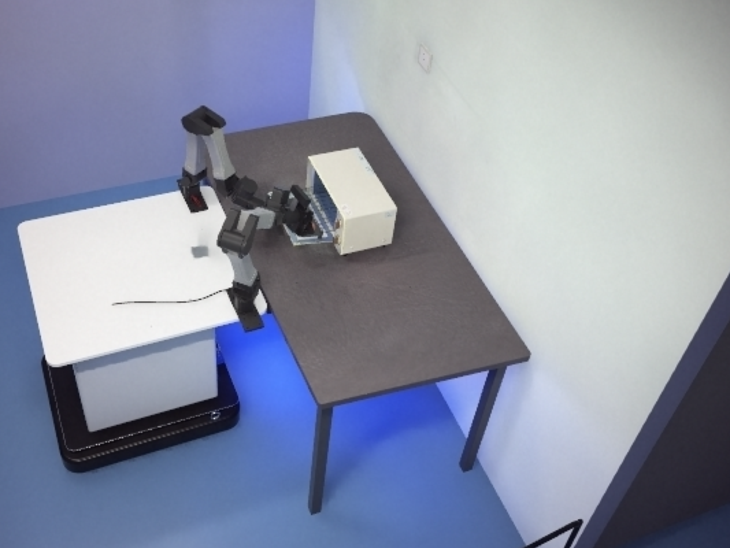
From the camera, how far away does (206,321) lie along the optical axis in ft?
9.118

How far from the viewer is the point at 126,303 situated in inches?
110.08

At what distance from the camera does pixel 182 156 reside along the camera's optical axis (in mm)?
4375

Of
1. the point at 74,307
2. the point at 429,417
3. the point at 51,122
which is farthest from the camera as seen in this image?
the point at 51,122

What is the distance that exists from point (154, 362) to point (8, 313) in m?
1.080

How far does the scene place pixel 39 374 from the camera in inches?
137.11

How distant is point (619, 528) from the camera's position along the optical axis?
306.2cm

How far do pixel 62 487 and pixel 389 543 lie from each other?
1.227 meters

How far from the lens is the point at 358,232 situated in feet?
9.713

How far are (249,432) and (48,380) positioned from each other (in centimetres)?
81.7

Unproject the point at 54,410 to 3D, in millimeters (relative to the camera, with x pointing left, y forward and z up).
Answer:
(1187, 3230, -520)

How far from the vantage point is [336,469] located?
3315 mm

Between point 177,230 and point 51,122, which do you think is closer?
point 177,230

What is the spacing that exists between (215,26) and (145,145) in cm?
71.9

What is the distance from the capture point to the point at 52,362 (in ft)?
8.545

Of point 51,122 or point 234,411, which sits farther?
point 51,122

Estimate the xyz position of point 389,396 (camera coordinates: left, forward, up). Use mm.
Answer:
(-102, 3582, -513)

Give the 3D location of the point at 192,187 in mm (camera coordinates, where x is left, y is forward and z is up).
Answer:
(641, 3142, 323)

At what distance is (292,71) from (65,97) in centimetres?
111.4

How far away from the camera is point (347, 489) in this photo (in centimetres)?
325.8

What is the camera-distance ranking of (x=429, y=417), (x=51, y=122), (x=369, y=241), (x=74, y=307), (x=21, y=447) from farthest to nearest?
(x=51, y=122), (x=429, y=417), (x=21, y=447), (x=369, y=241), (x=74, y=307)

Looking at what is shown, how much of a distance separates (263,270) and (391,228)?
18.61 inches
